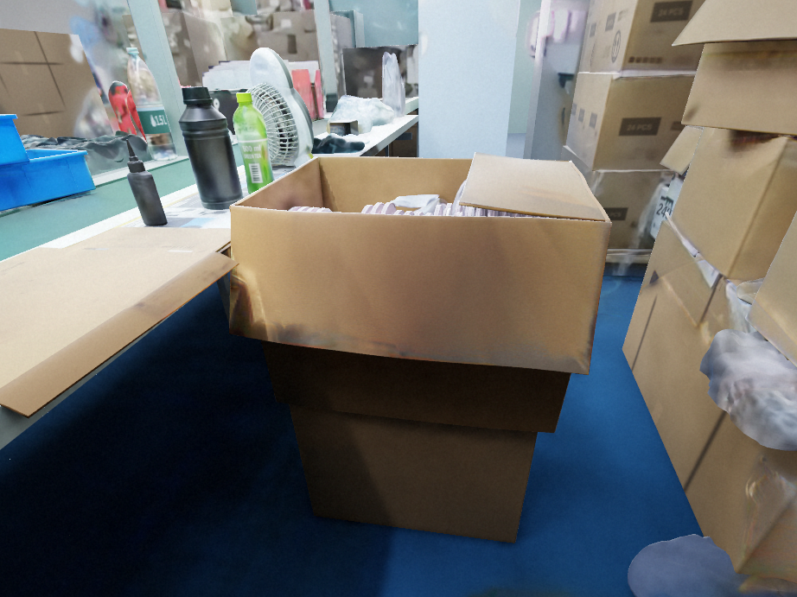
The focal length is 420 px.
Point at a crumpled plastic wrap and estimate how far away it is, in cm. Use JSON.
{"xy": [730, 367], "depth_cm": 79.8}
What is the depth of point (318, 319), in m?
0.69
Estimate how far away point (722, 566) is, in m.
0.95
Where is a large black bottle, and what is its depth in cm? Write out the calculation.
Position in the image: (213, 130)
Endpoints: (190, 161), (233, 149)
Size in pixels = sqrt((233 - 190)^2 + (161 - 149)^2) = 45 px
Real size ≈ 8.8 cm
Depth = focal length * real size / size in pixels = 420 * 8.8 / 45 = 82.1 cm
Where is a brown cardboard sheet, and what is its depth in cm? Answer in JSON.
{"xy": [16, 350], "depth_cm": 43.6}
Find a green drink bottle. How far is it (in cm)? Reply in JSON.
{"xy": [257, 146], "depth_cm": 91.9}
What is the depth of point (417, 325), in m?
0.65
